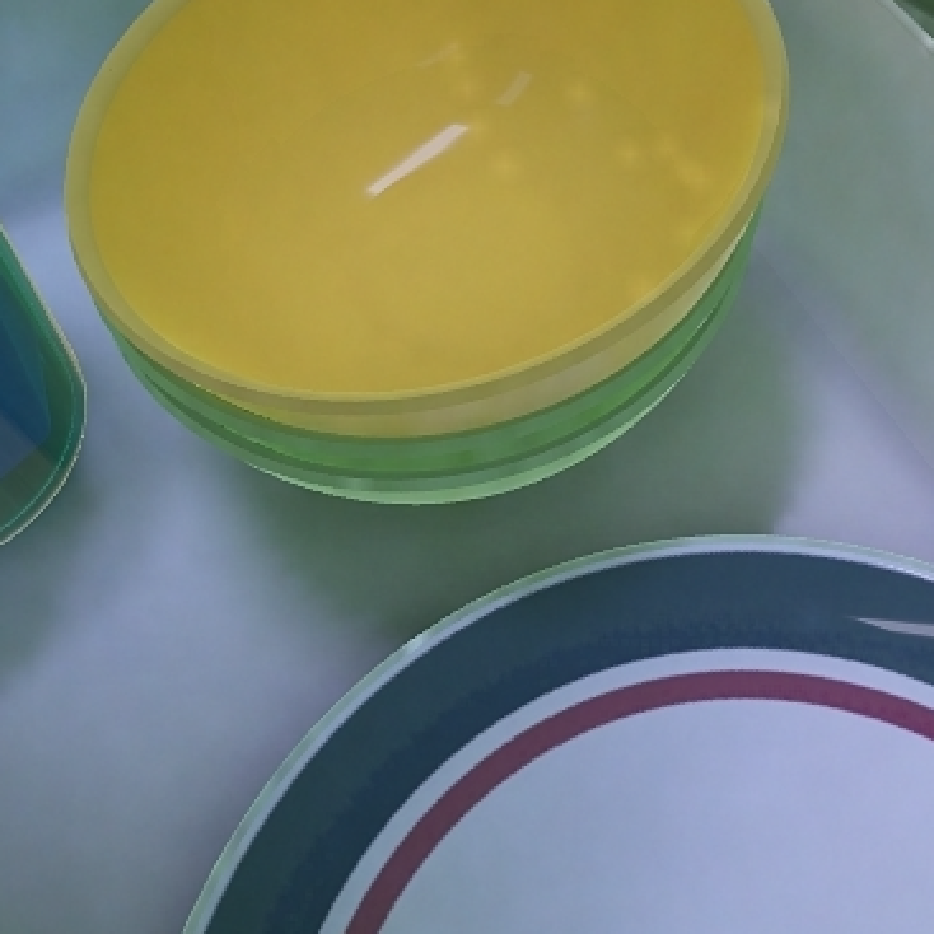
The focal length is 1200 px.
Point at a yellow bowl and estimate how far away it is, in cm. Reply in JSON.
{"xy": [288, 123], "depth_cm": 23.9}
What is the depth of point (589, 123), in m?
0.235
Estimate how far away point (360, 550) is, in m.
0.239
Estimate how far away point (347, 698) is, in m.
0.196
